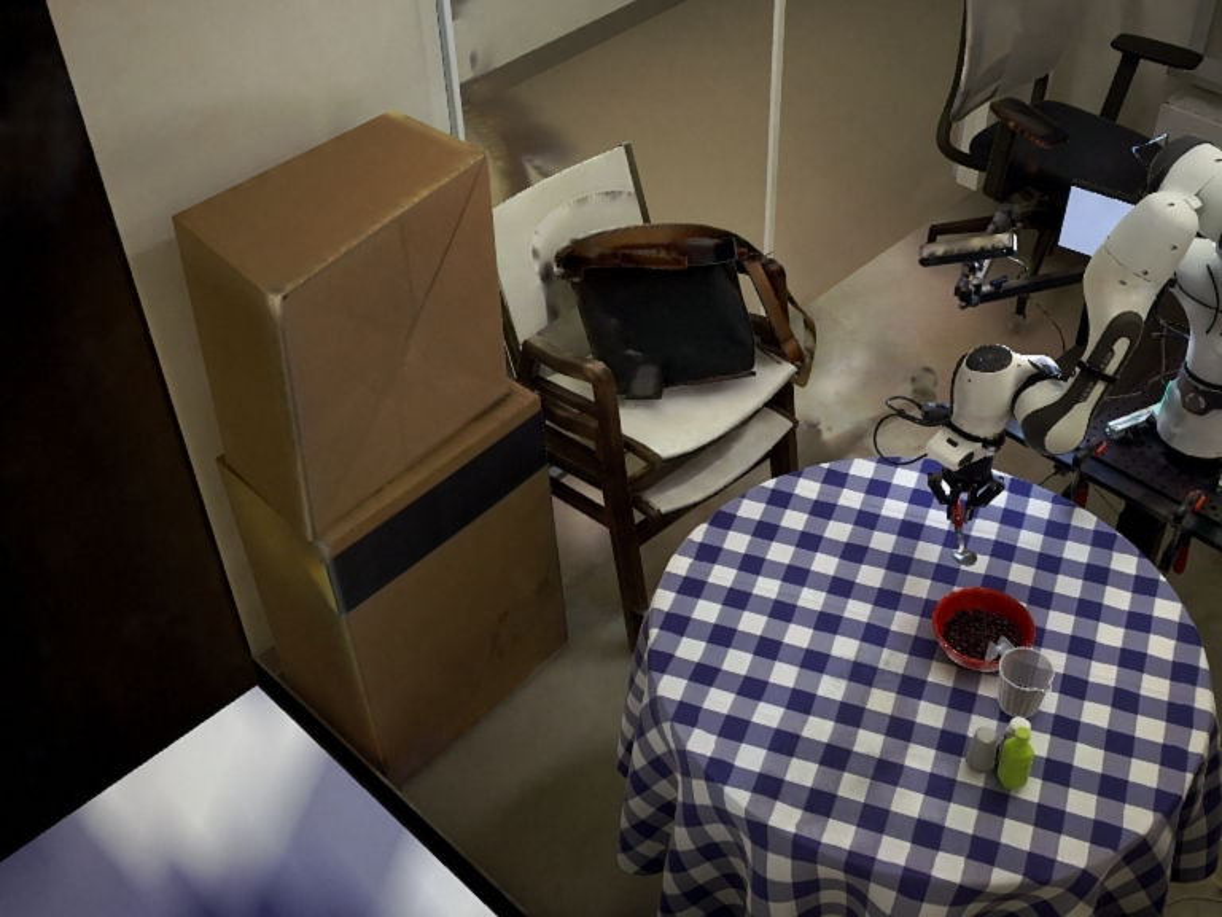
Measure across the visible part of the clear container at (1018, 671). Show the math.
Physical span ≈ 10.6 cm
Opposite edges: (1002, 709), (1028, 648)
Span in pixels = sqrt((1028 - 1002)^2 + (709 - 648)^2) = 66 px
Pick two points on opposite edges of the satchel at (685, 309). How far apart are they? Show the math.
Physical span ≈ 35.1 cm
Opposite edges: (679, 223), (691, 386)
Span in pixels = sqrt((691 - 679)^2 + (386 - 223)^2) = 163 px
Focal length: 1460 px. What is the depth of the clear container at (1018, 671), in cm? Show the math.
Depth = focal length * physical span / span in pixels = 1460 * 10.6 / 66 = 234.5 cm
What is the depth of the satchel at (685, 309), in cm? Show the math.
Depth = focal length * physical span / span in pixels = 1460 * 35.1 / 163 = 314.4 cm
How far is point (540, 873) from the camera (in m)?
2.981
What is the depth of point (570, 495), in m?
3.248
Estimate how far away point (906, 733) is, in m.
2.297
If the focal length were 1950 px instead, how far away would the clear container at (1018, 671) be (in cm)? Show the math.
Depth = focal length * physical span / span in pixels = 1950 * 10.6 / 66 = 313.2 cm
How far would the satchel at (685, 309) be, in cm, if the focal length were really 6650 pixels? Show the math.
Depth = focal length * physical span / span in pixels = 6650 * 35.1 / 163 = 1432.0 cm
